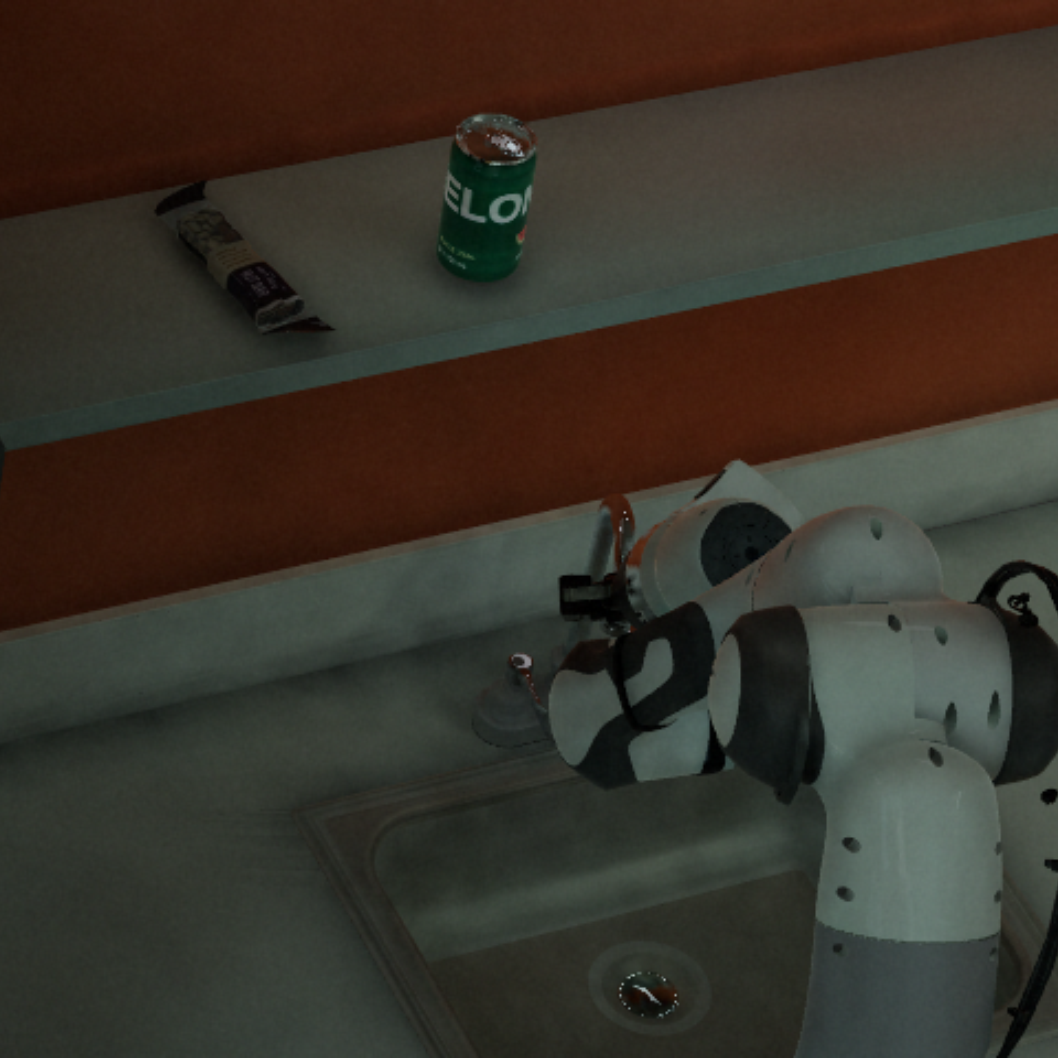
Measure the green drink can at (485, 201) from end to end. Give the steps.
Actual size ≈ 11.4 cm
Edge pixels: (472, 283), (500, 114)
Size in pixels = √((500 - 472)² + (283 - 114)²) = 171 px
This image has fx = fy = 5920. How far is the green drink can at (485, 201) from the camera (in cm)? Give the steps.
Distance from the camera = focal length · actual size / size in pixels = 5920 · 11.4 / 171 = 394.7 cm
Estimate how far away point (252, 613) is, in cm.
427.3
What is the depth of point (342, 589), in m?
4.30
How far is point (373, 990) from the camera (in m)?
4.14
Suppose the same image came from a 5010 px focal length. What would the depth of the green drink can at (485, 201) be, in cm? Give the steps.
Distance from the camera = focal length · actual size / size in pixels = 5010 · 11.4 / 171 = 334.0 cm
